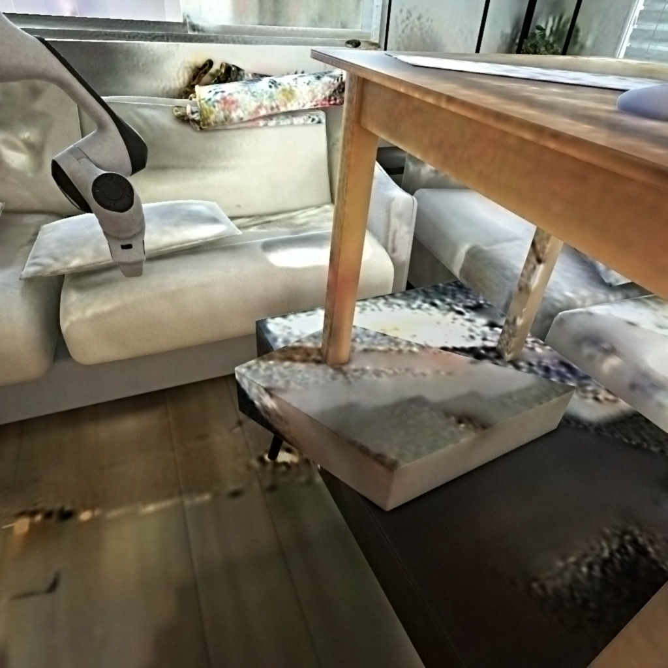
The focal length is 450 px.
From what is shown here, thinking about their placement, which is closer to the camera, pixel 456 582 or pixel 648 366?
pixel 456 582

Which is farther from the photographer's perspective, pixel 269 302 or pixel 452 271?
pixel 452 271

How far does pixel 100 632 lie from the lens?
2.879ft

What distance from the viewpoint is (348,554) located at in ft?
3.369

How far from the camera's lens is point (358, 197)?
582 mm

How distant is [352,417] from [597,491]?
394mm

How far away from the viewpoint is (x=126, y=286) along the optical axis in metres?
1.110

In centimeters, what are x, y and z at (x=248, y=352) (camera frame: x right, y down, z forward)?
(-26.0, 5.7, 138.6)

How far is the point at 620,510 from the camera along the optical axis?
666 millimetres

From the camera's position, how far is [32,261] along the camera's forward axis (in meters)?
1.125

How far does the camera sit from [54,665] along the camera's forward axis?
2.730ft

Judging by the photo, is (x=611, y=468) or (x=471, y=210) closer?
(x=611, y=468)

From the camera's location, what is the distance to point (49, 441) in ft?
4.047

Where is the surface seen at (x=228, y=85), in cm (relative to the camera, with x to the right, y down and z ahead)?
(-36.4, -85.8, 157.0)

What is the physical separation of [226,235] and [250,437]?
1.853 ft

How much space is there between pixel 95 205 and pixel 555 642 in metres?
0.946

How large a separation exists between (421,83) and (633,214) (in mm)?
186
